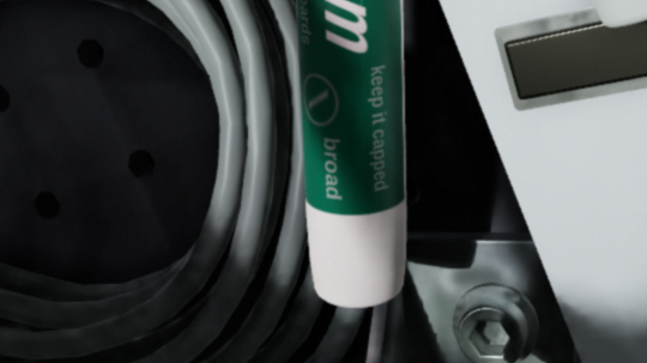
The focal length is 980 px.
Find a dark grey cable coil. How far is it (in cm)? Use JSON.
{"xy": [243, 246], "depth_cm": 17.5}
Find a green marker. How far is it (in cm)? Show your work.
Pixel: (349, 22)
Endpoints: (296, 11), (402, 7)
Span in pixels = √((402 − 296)² + (11 − 7)²) = 106 px
Real span ≈ 1.7 cm
Depth = focal length × real span / span in pixels = 980 × 1.7 / 106 = 15.7 cm
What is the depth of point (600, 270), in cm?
15.8
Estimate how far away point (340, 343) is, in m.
0.186
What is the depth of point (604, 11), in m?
0.134
